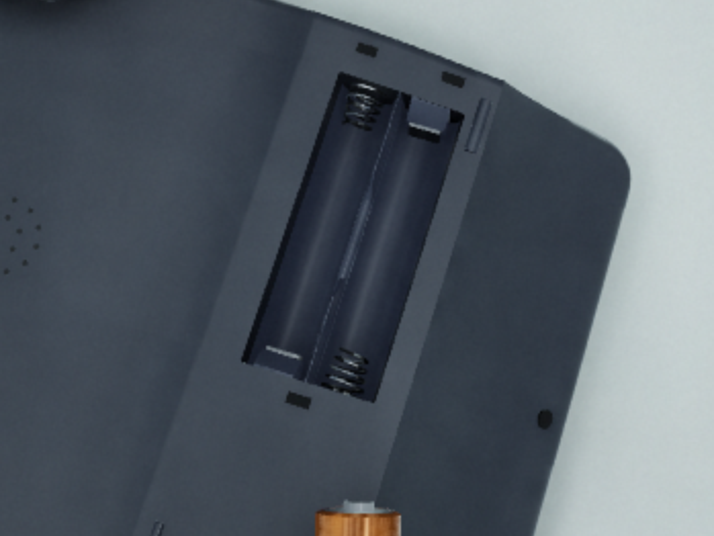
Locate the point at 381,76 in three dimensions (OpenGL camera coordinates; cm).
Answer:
(0.4, 3.4, -16.5)

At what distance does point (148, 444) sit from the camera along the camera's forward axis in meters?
0.155

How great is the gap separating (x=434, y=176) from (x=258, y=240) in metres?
0.035

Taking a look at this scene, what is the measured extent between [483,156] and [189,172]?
0.171 ft

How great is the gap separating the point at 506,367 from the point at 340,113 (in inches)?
2.22

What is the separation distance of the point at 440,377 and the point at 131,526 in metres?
0.057

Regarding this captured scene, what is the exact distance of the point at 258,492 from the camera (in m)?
0.152

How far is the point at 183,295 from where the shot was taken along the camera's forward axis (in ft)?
0.525

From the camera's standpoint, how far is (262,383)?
155 mm

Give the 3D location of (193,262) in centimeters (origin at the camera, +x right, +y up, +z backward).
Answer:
(-2.9, 0.1, -16.1)

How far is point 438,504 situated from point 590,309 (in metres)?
0.050

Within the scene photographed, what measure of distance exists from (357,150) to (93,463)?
73 millimetres

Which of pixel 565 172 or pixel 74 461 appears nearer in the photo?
pixel 74 461

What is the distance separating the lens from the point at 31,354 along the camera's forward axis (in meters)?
0.158

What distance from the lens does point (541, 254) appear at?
0.175m

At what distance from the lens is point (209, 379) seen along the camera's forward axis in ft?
0.511

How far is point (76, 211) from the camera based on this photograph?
0.532ft

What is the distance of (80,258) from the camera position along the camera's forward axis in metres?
0.161

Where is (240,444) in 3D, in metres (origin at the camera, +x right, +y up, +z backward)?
(-0.019, -0.029, -0.154)
